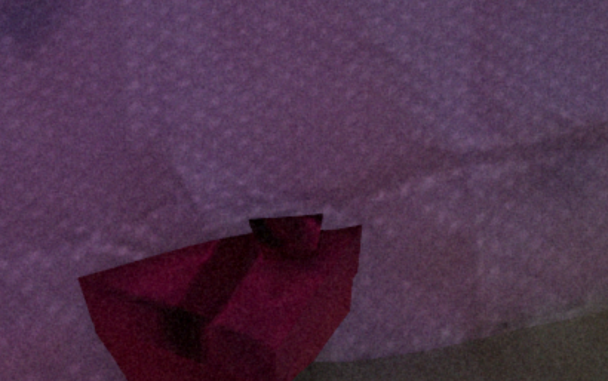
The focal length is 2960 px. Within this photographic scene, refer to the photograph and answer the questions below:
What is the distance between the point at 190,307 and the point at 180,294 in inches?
0.45

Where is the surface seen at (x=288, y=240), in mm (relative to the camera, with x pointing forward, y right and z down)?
(1564, -8, 27)

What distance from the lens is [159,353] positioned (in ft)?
5.144

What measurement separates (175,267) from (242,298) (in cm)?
4.3

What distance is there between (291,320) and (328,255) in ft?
0.170

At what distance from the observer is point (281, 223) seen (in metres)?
1.572

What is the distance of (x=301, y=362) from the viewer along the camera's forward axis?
5.293 feet

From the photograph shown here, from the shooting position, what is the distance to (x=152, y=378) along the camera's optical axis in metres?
1.582

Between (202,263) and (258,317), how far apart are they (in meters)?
0.051

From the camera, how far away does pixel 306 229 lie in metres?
1.570

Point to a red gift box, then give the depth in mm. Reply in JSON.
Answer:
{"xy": [205, 304], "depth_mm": 1546}

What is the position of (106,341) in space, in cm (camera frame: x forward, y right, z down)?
(158.2, -10.6, 8.1)

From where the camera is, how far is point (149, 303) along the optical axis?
5.075ft

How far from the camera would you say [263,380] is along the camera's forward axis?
60.67 inches

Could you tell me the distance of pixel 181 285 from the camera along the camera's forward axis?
155.6 centimetres
